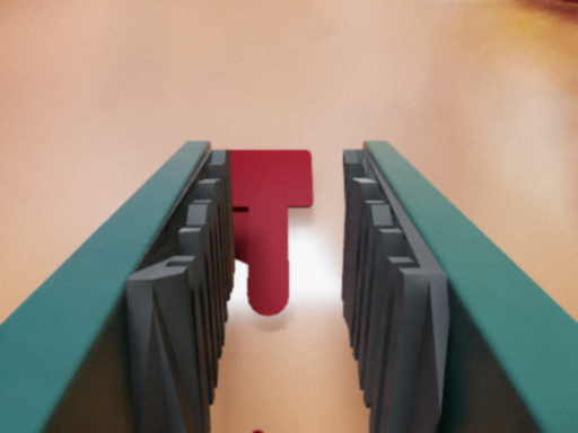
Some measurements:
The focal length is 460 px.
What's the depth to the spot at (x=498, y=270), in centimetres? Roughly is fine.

4 cm

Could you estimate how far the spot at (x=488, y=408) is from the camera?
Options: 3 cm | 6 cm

3 cm

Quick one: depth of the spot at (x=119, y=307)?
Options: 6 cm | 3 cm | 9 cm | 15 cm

3 cm

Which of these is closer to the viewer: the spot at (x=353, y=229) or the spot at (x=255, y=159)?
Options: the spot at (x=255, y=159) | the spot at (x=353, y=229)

the spot at (x=353, y=229)

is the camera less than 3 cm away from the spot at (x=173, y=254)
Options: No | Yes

No

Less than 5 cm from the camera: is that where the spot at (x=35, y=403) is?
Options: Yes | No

Yes

